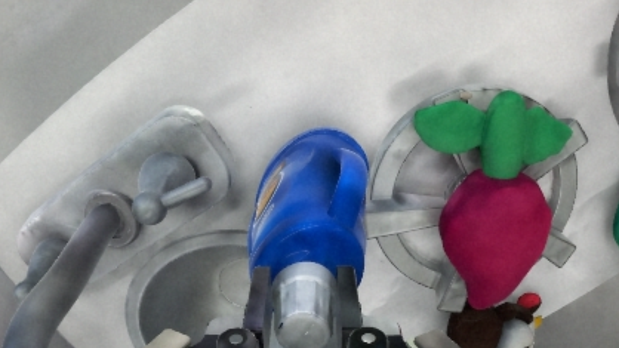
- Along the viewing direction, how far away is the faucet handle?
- 22 cm
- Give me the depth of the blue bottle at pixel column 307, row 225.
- 18 cm
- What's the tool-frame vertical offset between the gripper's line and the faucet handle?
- up: 2 cm
